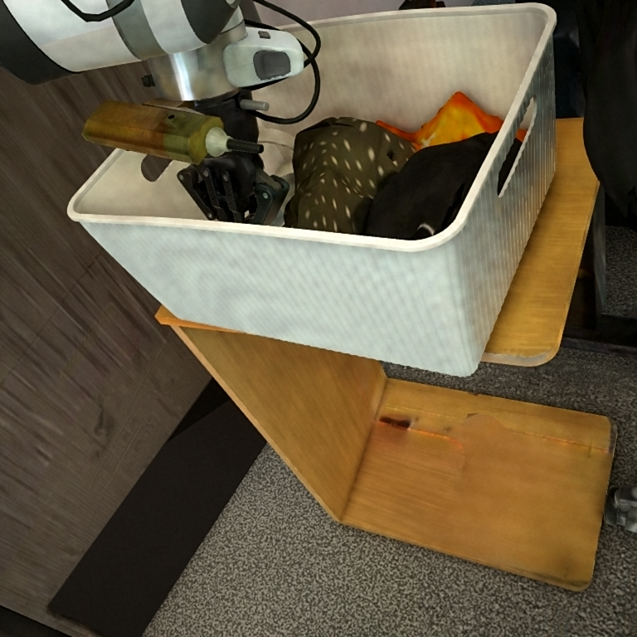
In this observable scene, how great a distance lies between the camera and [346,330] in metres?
0.543

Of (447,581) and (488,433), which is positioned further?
(488,433)

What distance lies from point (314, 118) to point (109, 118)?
28.4cm

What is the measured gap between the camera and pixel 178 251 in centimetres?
55.4

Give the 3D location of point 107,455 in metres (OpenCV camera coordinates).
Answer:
(-0.336, 0.218, 1.010)

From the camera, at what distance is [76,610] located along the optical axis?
1.031 m

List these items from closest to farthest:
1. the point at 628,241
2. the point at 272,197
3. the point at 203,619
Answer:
the point at 272,197
the point at 203,619
the point at 628,241

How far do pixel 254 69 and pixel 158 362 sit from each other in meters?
0.628

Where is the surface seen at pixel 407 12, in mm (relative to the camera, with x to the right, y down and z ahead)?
(84, -287, 598)

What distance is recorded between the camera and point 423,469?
1189 mm

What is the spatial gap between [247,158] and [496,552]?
800 mm

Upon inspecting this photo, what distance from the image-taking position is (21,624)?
990 millimetres

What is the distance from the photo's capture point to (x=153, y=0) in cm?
40.2

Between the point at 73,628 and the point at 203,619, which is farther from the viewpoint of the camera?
the point at 203,619

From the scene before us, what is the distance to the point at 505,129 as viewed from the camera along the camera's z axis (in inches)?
17.87

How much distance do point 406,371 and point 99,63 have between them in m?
1.021

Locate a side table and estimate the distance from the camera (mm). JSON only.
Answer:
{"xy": [396, 435], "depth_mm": 1251}

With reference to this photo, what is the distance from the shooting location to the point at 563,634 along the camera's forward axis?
0.968 metres
